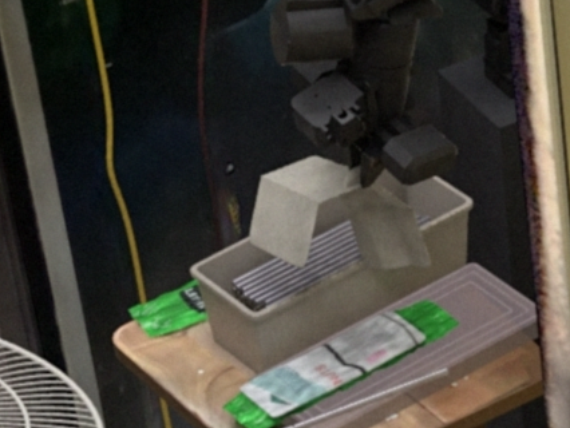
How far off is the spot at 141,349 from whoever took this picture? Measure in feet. Approximately 10.7 ft.
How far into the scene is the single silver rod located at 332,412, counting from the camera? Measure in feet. Approximately 10.2 ft.
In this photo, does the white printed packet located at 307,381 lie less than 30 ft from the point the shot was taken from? Yes.
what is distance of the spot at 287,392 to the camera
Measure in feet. Approximately 10.3 ft.
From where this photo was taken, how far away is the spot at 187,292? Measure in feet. Approximately 10.9 ft.
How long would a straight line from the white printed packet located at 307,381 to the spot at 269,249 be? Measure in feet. Approximately 0.5 ft.
